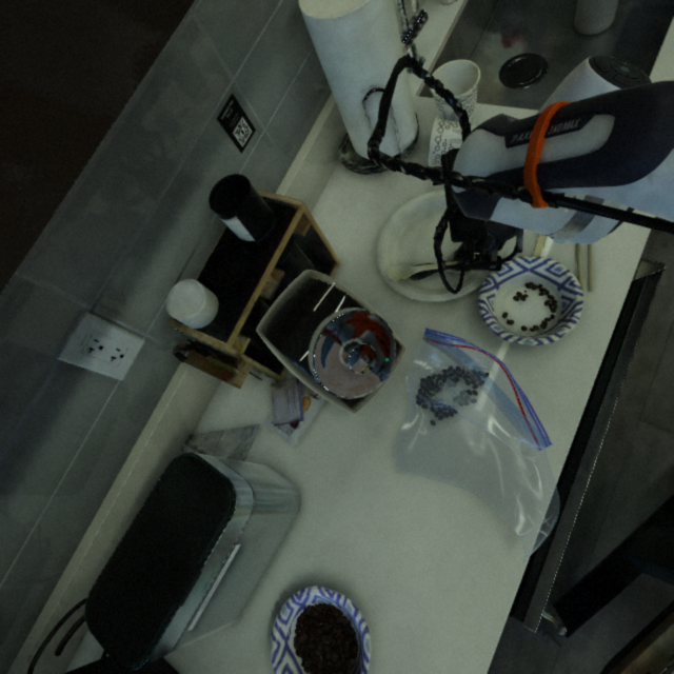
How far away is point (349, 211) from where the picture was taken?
2.976 feet

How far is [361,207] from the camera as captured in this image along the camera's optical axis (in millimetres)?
900

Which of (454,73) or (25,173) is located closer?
(25,173)

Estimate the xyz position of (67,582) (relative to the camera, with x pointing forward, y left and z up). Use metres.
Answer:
(0.706, 0.428, -0.391)

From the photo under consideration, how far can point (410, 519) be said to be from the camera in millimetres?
676

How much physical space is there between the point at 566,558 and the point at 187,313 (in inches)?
51.30

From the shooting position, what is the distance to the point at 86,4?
188 millimetres

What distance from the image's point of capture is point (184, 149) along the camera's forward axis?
642 millimetres

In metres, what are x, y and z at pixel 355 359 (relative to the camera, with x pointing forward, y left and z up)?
(0.595, -0.025, -0.030)

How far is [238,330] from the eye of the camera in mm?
661

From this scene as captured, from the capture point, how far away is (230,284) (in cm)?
66.9

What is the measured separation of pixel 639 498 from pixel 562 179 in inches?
53.16

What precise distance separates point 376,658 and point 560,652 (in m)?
0.93

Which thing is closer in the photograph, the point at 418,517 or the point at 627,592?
the point at 418,517

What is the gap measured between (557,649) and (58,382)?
4.700 ft

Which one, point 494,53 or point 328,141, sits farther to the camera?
point 494,53

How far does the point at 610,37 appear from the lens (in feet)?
3.44
